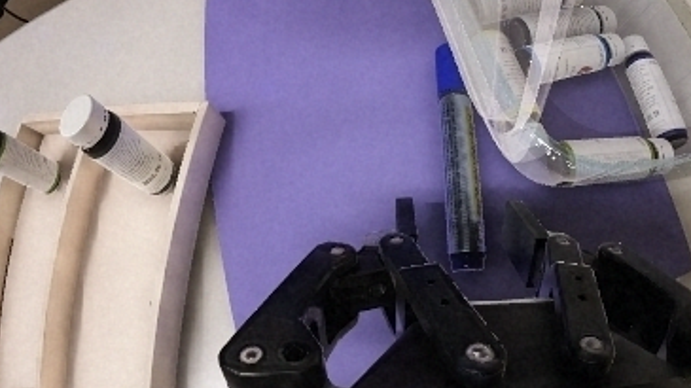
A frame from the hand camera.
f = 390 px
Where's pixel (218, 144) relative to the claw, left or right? I'd say left.
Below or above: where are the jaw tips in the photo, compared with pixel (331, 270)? The jaw tips appear above pixel (331, 270) in the photo.
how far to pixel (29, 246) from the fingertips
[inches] That's about 11 inches.
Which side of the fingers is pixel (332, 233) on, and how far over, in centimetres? Should be 6 centimetres to the left.
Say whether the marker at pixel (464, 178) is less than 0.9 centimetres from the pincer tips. No.
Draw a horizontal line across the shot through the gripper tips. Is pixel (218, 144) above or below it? Pixel (218, 144) appears above the gripper tips in the shot.
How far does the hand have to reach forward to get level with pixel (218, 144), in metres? Still 0.05 metres.
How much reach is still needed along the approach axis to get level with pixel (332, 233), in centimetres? Approx. 2 centimetres.
